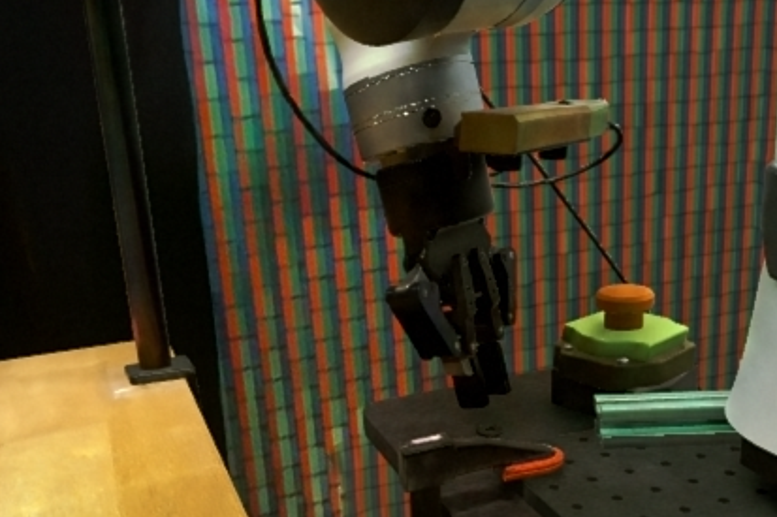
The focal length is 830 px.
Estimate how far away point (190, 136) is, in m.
0.961
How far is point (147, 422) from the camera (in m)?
0.611
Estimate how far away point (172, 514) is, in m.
0.475
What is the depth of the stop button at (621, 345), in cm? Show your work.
Physical span ~ 9.9 cm
Endpoints: (553, 363), (688, 328)
Span in pixels = sqrt((688 - 553)**2 + (363 - 328)**2) = 139 px
Depth = focal length * physical span / span in pixels = 830 * 9.9 / 139 = 59.1 cm
